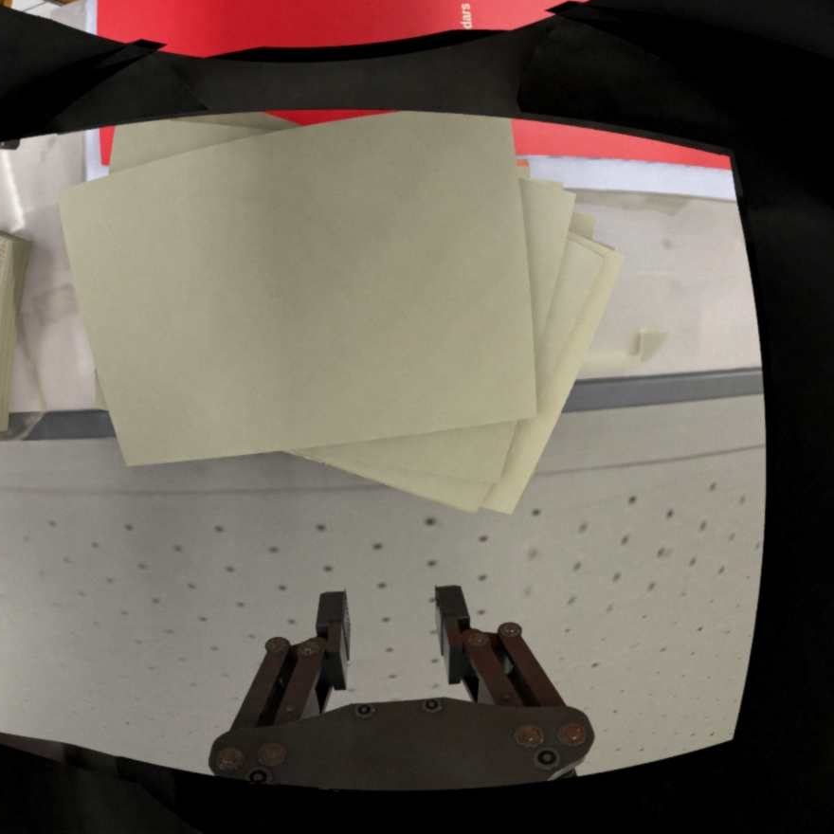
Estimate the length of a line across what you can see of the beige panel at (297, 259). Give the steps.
Real size ≈ 15.8 cm
Edges: (280, 130), (323, 445)
Size in pixels = √((323 - 280)² + (445 - 130)²) = 318 px
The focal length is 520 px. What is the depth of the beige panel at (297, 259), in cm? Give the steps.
Distance = focal length · real size / size in pixels = 520 · 15.8 / 318 = 25.8 cm
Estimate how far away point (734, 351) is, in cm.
32.8
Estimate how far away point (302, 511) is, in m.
0.37
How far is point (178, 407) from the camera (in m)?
0.27
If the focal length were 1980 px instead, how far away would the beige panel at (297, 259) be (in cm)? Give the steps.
Distance = focal length · real size / size in pixels = 1980 · 15.8 / 318 = 98.4 cm
